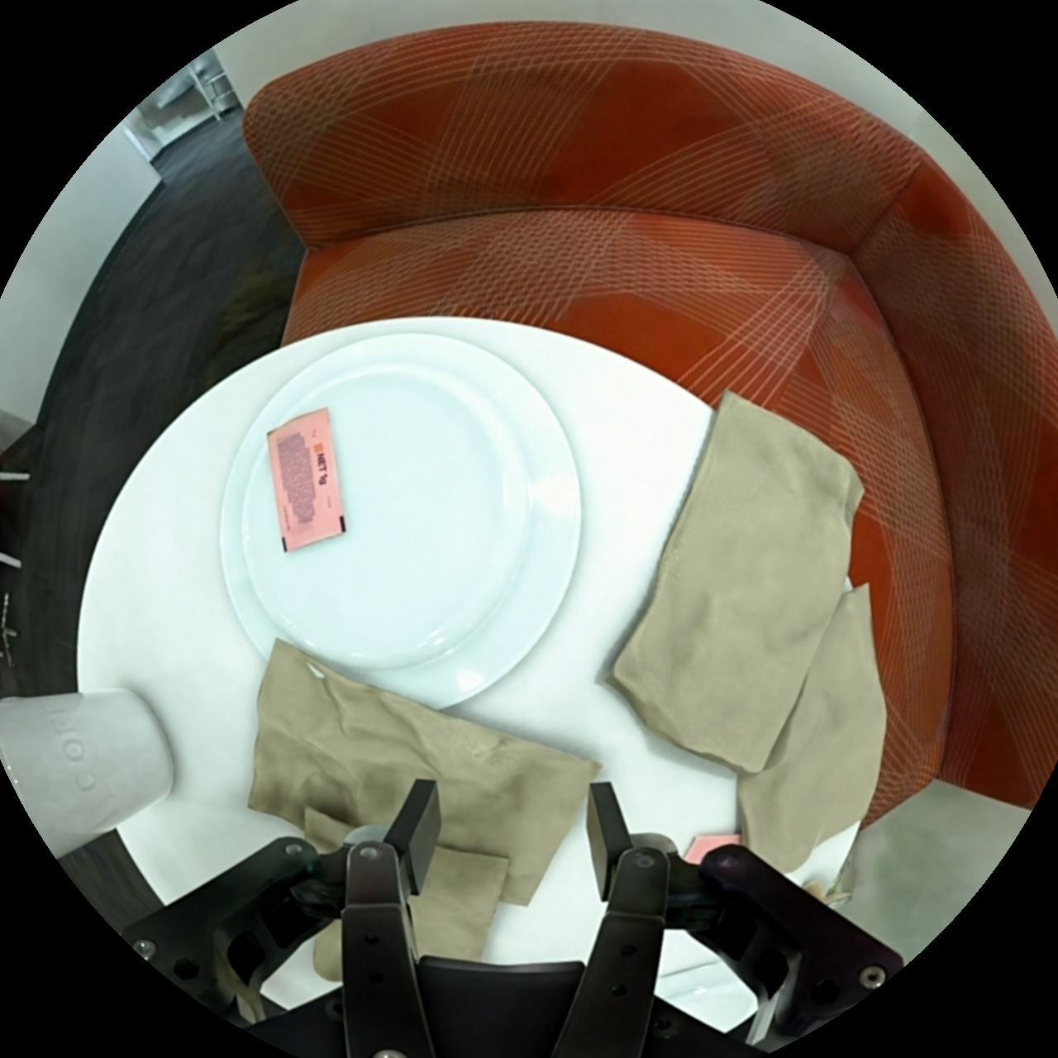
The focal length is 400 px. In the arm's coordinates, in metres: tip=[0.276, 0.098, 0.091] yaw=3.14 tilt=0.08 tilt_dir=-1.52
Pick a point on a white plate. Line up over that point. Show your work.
White plate: pixel (480, 576)
Going straight down, the gripper lands at: (516, 760)
Offset right in the image ≈ -0.013 m
Offset up in the image ≈ 0.079 m
Image right, in the arm's axes = (cos(yaw), sin(yaw)) = (cos(3.14), sin(3.14)) = (-1.000, 0.002)
Image up, in the arm's axes = (-sin(yaw), cos(yaw)) = (-0.002, -1.000)
Move = offset right × image right + offset up × image up = -0.013 × (-1.000, 0.002) + 0.079 × (-0.002, -1.000) = (0.013, -0.079) m
Goal = tip + move = (0.276, 0.098) + (0.013, -0.079) = (0.289, 0.019) m
Length of the move = √(0.013² + (-0.079)²) = 0.080 m
Already lined up (within 0.02 m)? 0.080 ≥ 0.02, so no
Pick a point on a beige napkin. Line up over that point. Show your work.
Beige napkin: pixel (778, 599)
Going straight down, the gripper lands at: (516, 760)
Offset right in the image ≈ 0.123 m
Offset up in the image ≈ 0.065 m
Image right, in the arm's axes = (cos(yaw), sin(yaw)) = (cos(3.14), sin(3.14)) = (-1.000, 0.002)
Image up, in the arm's axes = (-sin(yaw), cos(yaw)) = (-0.002, -1.000)
Move = offset right × image right + offset up × image up = 0.123 × (-1.000, 0.002) + 0.065 × (-0.002, -1.000) = (-0.123, -0.065) m
Goal = tip + move = (0.276, 0.098) + (-0.123, -0.065) = (0.153, 0.033) m
Length of the move = √((-0.123)² + (-0.065)²) = 0.139 m
Already lined up (within 0.02 m)? 0.139 ≥ 0.02, so no
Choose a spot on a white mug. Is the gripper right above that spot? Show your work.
White mug: pixel (131, 740)
Going straight down, the gripper lands at: (516, 760)
Offset right in the image ≈ -0.227 m
Offset up in the image ≈ -0.028 m, ignoring height (the point only appears above the landing spot because of the viewpoint)
Image right, in the arm's axes = (cos(yaw), sin(yaw)) = (cos(3.14), sin(3.14)) = (-1.000, 0.002)
Image up, in the arm's axes = (-sin(yaw), cos(yaw)) = (-0.002, -1.000)
Move = offset right × image right + offset up × image up = -0.227 × (-1.000, 0.002) + (-0.028) × (-0.002, -1.000) = (0.227, 0.028) m
Goal = tip + move = (0.276, 0.098) + (0.227, 0.028) = (0.503, 0.126) m
Length of the move = √(0.227² + 0.028²) = 0.229 m
Lined up (within 0.02 m)? 0.229 ≥ 0.02, so no
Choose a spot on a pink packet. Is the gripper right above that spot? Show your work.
Pink packet: pixel (312, 457)
Going straight down, the gripper lands at: (516, 760)
Offset right in the image ≈ -0.092 m
Offset up in the image ≈ 0.131 m
Image right, in the arm's axes = (cos(yaw), sin(yaw)) = (cos(3.14), sin(3.14)) = (-1.000, 0.002)
Image up, in the arm's axes = (-sin(yaw), cos(yaw)) = (-0.002, -1.000)
Move = offset right × image right + offset up × image up = -0.092 × (-1.000, 0.002) + 0.131 × (-0.002, -1.000) = (0.092, -0.131) m
Goal = tip + move = (0.276, 0.098) + (0.092, -0.131) = (0.368, -0.033) m
Length of the move = √(0.092² + (-0.131)²) = 0.160 m
Lined up (within 0.02 m)? 0.160 ≥ 0.02, so no
